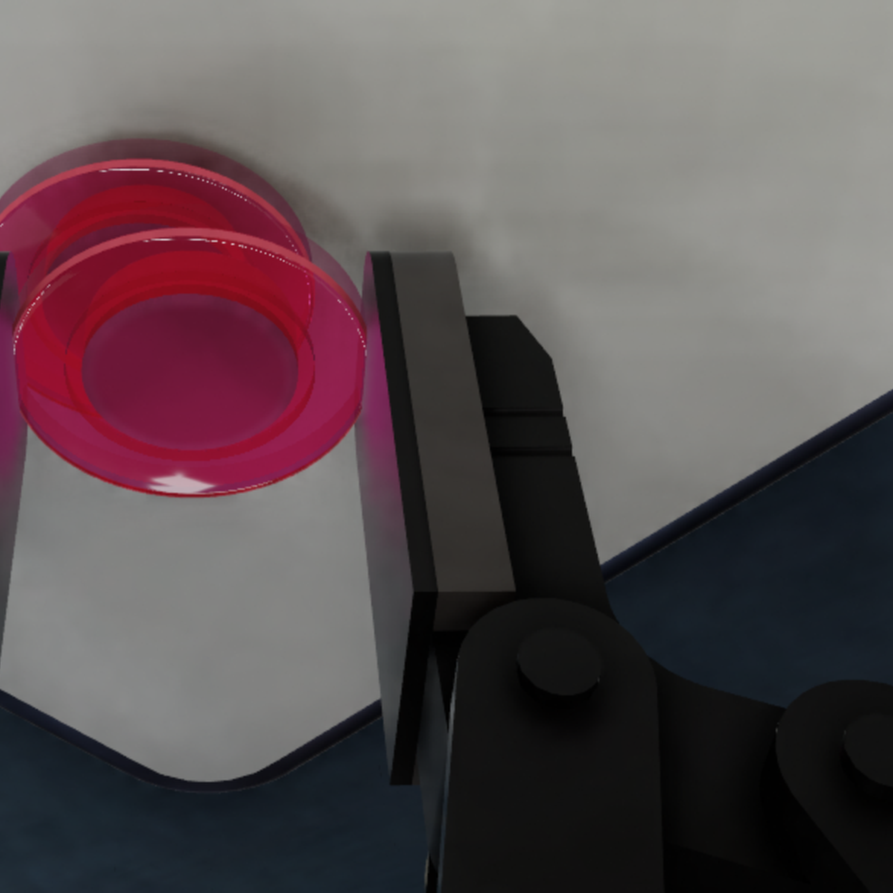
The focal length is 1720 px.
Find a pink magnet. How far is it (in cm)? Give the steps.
Location: (195, 330)
Edges: (13, 350), (366, 350)
Span in pixels = 366 - 13 = 353 px
Actual span ≈ 2.9 cm
Depth = focal length · actual span / span in pixels = 1720 · 2.9 / 353 = 14.1 cm
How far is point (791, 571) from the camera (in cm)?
19.4
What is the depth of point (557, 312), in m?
0.162
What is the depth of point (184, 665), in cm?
19.7
